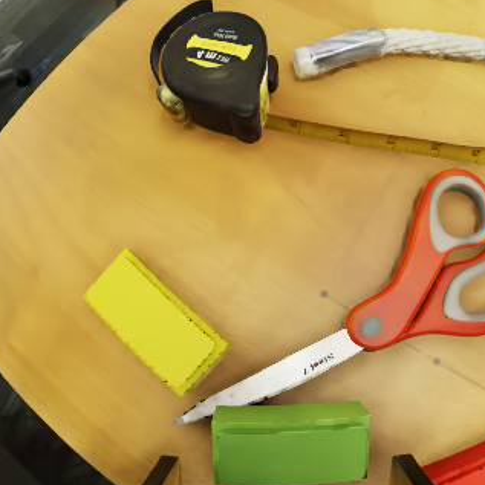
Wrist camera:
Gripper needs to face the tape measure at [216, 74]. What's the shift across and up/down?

left: 3.4 cm, then up: 17.8 cm

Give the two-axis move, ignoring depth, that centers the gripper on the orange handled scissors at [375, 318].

right: 3.9 cm, then up: 6.3 cm

